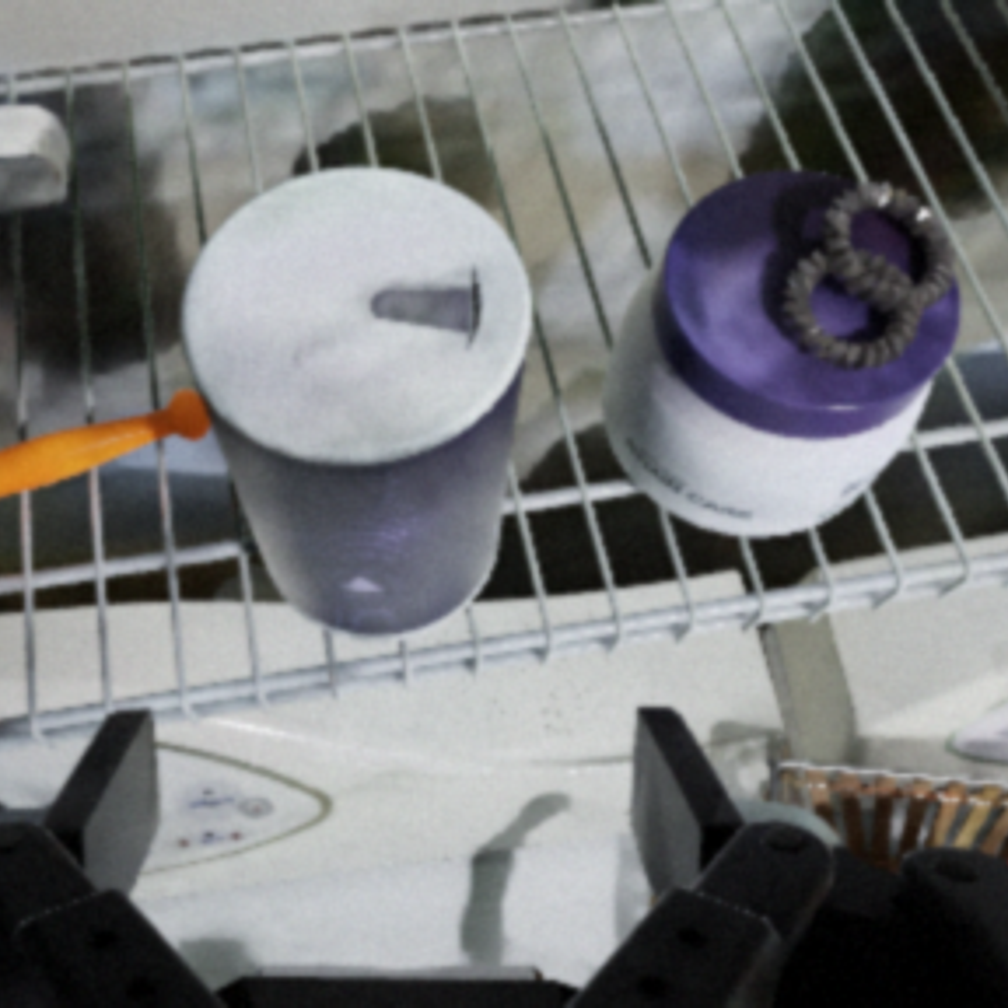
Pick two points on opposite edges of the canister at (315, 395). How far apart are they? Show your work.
Real span ≈ 8.0 cm
Edges: (192, 378), (514, 424)
Span in the image = sqrt((514 - 192)^2 + (424 - 378)^2) = 325 px
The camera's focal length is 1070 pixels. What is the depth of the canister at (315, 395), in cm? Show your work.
Depth = focal length * real span / span in the image = 1070 * 8.0 / 325 = 26.3 cm
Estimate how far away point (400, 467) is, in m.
0.245
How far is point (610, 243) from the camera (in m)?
0.712
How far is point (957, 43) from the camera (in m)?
0.603
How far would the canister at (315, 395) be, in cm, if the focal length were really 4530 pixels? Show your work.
Depth = focal length * real span / span in the image = 4530 * 8.0 / 325 = 111.5 cm
